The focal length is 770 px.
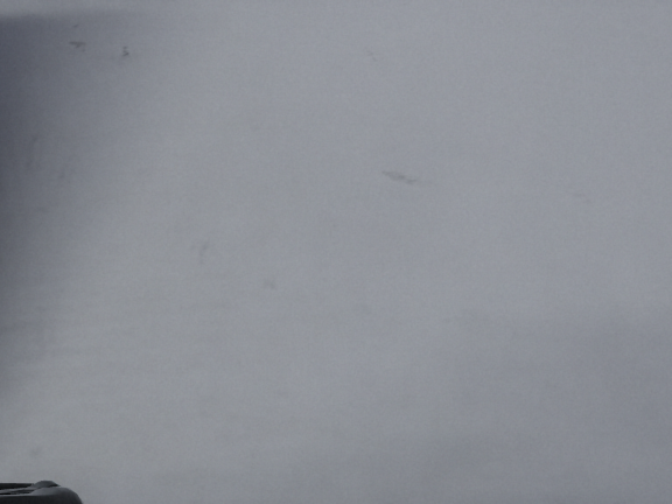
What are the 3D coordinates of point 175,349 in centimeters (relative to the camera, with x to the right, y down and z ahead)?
(-3.4, 2.0, 16.5)

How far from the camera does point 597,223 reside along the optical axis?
18.8 cm

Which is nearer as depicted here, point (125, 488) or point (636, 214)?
point (125, 488)

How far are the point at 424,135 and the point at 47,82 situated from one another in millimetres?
114

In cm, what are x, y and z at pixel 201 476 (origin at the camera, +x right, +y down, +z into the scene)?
(-2.5, 4.1, 14.4)

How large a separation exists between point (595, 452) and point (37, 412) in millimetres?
108

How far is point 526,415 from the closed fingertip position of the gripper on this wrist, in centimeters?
5.8

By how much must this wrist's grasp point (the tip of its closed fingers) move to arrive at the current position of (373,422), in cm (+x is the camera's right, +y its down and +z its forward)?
(0.0, 0.4, 5.0)

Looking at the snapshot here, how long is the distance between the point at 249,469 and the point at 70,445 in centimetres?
3.5

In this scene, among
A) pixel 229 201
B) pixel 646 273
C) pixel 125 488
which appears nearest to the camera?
pixel 125 488

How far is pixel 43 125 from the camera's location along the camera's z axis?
0.221 meters

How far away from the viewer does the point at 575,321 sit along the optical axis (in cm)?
16.7

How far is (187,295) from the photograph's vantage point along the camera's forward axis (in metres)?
0.175

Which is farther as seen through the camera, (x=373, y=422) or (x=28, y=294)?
(x=28, y=294)

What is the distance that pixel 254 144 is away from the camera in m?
0.213

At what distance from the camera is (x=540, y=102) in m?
0.224

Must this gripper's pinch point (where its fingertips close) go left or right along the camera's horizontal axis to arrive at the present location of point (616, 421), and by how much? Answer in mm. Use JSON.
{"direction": "right", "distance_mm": 47}

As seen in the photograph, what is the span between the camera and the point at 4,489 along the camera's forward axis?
0.092 meters

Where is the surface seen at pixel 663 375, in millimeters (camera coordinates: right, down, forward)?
(67, 25, 156)

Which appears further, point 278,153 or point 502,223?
point 278,153

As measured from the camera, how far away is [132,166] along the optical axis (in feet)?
0.681

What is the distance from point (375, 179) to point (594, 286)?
6.2cm

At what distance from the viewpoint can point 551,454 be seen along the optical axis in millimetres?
145

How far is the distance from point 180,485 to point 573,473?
0.072 meters

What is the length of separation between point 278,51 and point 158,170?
6.4cm

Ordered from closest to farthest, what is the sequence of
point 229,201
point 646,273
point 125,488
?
point 125,488
point 646,273
point 229,201
